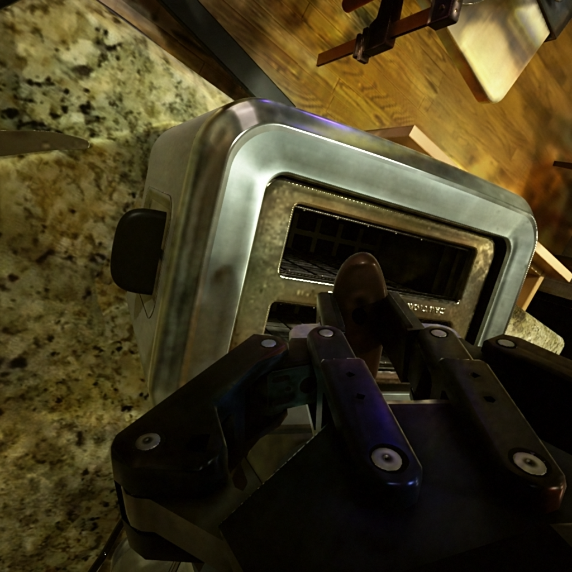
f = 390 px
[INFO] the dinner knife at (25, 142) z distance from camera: 299 mm
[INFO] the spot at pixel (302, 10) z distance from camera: 1238 mm
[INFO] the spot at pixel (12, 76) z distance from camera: 288 mm
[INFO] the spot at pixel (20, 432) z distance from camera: 358 mm
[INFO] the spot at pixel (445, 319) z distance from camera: 282 mm
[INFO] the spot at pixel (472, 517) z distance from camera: 67 mm
